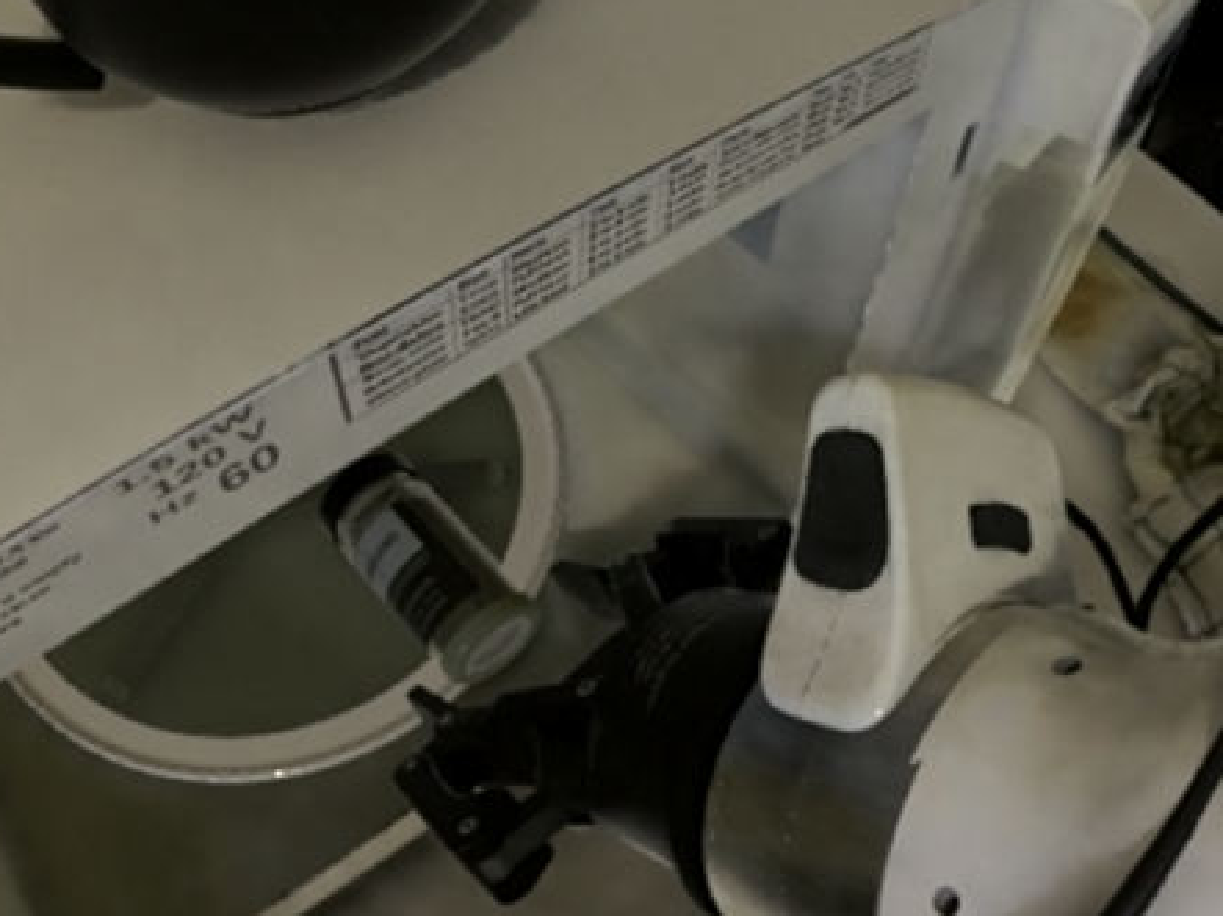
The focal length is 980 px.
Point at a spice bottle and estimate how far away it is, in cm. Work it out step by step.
Pixel: (394, 527)
Opposite edges: (356, 495), (511, 660)
Apparent size = sqrt((511 - 356)^2 + (660 - 495)^2) = 226 px
Real size: about 8.9 cm
Distance from the camera = focal length * real size / apparent size = 980 * 8.9 / 226 = 38.6 cm
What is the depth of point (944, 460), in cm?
17.4
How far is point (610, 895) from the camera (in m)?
0.363
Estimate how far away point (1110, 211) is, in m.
0.606
